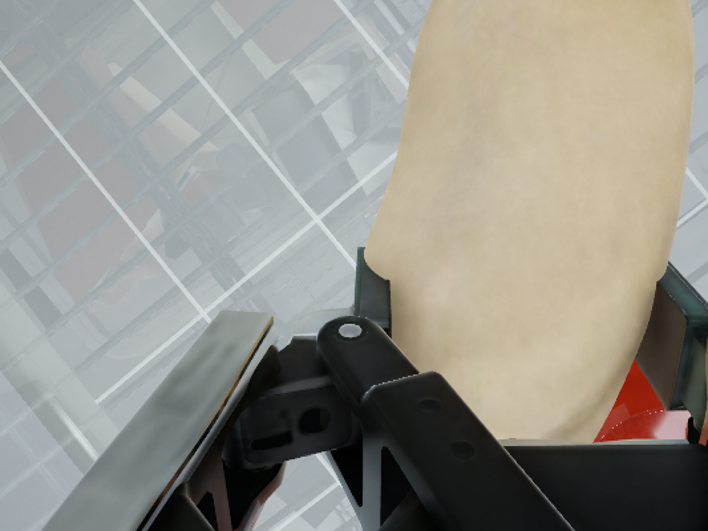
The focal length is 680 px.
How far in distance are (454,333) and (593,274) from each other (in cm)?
2.9

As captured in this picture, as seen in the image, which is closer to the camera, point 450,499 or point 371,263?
point 450,499

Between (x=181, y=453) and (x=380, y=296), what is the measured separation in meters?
0.061

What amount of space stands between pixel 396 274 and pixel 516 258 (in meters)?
0.025

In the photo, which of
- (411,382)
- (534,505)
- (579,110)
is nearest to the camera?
(534,505)

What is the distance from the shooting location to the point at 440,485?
8.0 centimetres

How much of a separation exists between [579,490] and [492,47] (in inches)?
3.40

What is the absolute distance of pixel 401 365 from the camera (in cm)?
10.9

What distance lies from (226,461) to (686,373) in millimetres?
88

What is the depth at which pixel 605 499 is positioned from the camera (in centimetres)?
8.5

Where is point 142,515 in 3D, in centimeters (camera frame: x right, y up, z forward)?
(-2.3, -2.8, 7.6)

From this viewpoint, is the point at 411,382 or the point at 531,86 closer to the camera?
the point at 411,382

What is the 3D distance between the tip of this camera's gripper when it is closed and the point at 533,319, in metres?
0.037

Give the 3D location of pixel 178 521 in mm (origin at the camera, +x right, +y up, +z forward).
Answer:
(-21, -30, 81)

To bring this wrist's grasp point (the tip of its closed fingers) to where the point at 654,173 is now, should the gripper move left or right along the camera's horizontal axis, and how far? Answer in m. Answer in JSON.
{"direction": "right", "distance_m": 0.023}

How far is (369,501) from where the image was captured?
4.16 inches

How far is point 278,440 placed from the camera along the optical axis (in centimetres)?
11.8

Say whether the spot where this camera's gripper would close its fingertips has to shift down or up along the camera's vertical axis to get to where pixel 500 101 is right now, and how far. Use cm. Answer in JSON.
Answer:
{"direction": "up", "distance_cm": 3.5}

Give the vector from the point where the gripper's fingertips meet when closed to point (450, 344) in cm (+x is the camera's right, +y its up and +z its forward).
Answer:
(-1.7, -1.3, -3.3)

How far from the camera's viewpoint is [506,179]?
131 mm

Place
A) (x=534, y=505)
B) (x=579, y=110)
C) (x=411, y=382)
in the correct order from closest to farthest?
(x=534, y=505)
(x=411, y=382)
(x=579, y=110)

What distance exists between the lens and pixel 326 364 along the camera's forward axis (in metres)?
0.116

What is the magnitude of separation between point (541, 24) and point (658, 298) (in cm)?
6.0

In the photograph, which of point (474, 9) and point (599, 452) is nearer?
point (599, 452)

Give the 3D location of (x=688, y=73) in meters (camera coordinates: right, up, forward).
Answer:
(0.068, 0.039, 0.137)

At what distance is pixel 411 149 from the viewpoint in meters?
0.148

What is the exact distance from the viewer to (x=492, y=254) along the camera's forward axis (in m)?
0.132
